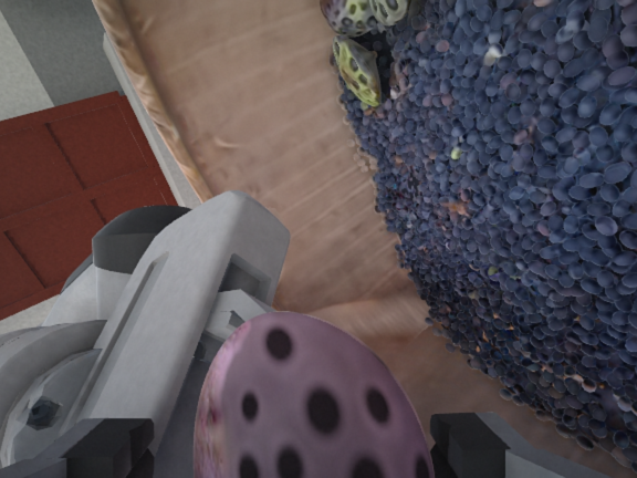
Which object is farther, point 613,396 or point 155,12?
point 155,12

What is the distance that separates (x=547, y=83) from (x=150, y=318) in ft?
1.096

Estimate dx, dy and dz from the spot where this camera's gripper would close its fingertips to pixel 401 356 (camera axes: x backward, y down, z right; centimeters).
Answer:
(-43.1, 12.6, 12.9)

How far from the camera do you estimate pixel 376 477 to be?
6.2 cm

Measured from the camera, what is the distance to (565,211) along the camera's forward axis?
0.290 m

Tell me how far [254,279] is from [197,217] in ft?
0.132

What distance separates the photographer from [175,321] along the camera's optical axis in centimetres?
12.0

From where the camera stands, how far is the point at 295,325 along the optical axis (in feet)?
0.234

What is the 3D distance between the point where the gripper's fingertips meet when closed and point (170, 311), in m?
0.067

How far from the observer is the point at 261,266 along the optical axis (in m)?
0.146

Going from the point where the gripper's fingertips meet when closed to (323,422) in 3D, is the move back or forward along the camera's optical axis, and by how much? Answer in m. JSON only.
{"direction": "back", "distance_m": 0.021}

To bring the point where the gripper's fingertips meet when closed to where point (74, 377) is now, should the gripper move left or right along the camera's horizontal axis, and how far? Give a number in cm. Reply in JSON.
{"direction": "left", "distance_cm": 9.0}

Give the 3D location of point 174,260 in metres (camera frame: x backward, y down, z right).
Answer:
(-0.149, 0.009, -0.062)

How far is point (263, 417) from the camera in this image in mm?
65

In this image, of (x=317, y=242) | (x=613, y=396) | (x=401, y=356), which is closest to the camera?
(x=613, y=396)

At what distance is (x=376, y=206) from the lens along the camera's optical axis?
56.4 cm

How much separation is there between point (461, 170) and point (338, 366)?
368 millimetres

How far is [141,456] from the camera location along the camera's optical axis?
0.257 ft

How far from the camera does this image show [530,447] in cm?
6.7

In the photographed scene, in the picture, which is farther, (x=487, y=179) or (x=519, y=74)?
(x=487, y=179)

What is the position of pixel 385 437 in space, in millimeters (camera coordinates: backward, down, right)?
(-64, 37, 12)

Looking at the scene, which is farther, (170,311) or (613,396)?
(613,396)

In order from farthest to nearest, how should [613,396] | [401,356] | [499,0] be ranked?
[401,356] → [613,396] → [499,0]

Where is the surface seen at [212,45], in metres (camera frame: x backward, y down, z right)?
(-0.427, -0.238, -0.131)

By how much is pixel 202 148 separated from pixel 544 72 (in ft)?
1.272

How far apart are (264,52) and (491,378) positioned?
1.735 feet
